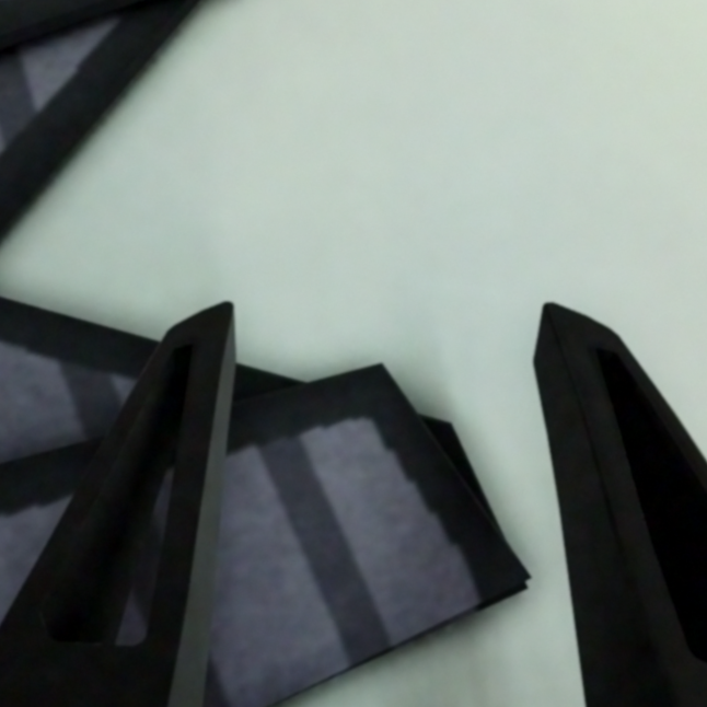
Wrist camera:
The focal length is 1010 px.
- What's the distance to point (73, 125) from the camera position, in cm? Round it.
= 17
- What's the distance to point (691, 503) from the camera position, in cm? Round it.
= 10
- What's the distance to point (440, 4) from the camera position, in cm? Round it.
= 20
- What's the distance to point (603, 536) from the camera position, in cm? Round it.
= 9
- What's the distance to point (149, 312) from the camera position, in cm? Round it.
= 17
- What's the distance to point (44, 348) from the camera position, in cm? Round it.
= 16
